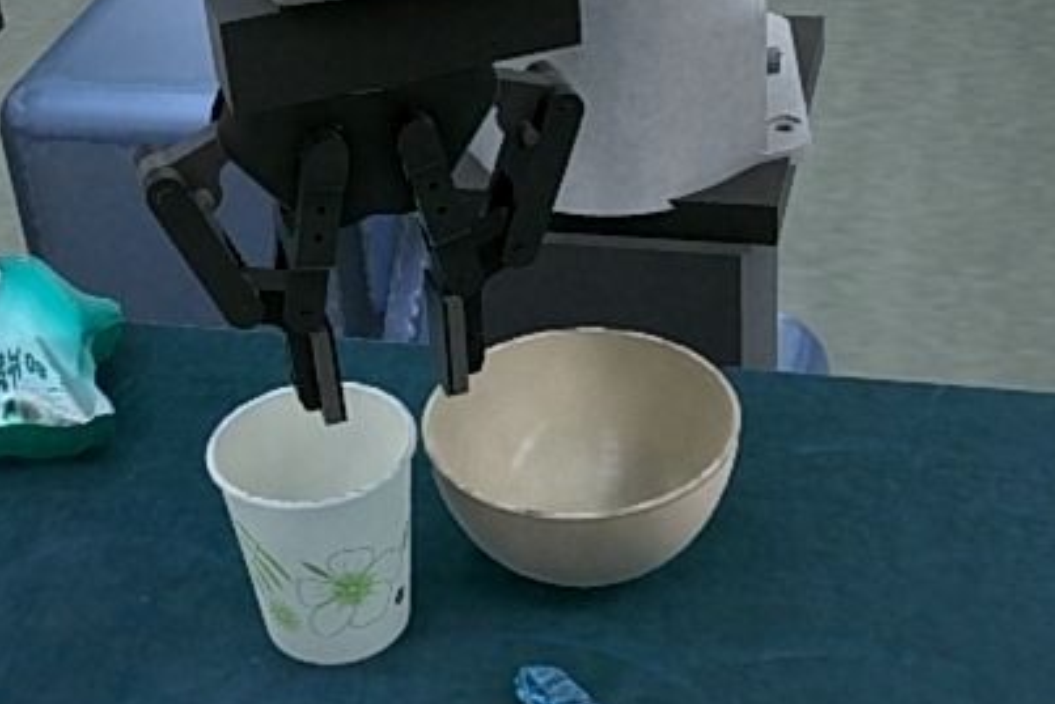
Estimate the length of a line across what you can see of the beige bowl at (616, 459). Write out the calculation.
True span ≈ 11.0 cm
Opposite edges: (427, 456), (735, 456)
Span in the image = 735 − 427 = 308 px
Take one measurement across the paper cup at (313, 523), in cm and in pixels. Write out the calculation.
True span ≈ 6.3 cm
Opposite edges: (233, 523), (411, 523)
Span in the image = 411 − 233 = 178 px
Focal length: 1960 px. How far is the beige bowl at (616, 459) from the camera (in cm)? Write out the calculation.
Depth = focal length × true span / span in the image = 1960 × 11.0 / 308 = 70.0 cm
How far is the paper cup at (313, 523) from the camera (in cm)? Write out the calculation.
Depth = focal length × true span / span in the image = 1960 × 6.3 / 178 = 69.4 cm
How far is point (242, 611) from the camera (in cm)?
73.5
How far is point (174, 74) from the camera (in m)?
1.062
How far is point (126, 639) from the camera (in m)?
0.729
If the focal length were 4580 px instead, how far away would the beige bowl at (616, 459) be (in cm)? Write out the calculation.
Depth = focal length × true span / span in the image = 4580 × 11.0 / 308 = 163.6 cm
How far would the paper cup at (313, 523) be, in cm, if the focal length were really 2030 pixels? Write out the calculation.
Depth = focal length × true span / span in the image = 2030 × 6.3 / 178 = 71.8 cm
